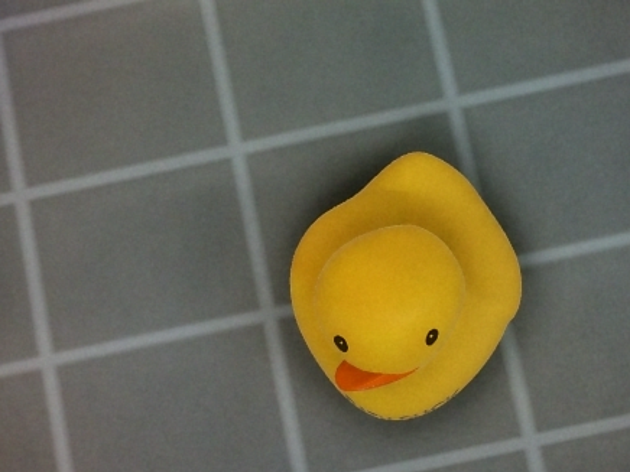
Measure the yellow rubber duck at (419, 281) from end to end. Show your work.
Physical size ≈ 4.7 cm
Edges: (316, 360), (498, 222)
Apparent size = √((498 - 316)² + (360 - 222)²) = 228 px
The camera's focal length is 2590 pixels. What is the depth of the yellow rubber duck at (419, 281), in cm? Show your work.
Depth = focal length · physical size / apparent size = 2590 · 4.7 / 228 = 53.4 cm
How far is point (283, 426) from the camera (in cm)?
53.3
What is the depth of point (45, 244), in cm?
55.2
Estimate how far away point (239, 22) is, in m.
0.57
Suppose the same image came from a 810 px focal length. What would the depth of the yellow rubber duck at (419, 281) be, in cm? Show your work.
Depth = focal length · physical size / apparent size = 810 · 4.7 / 228 = 16.7 cm
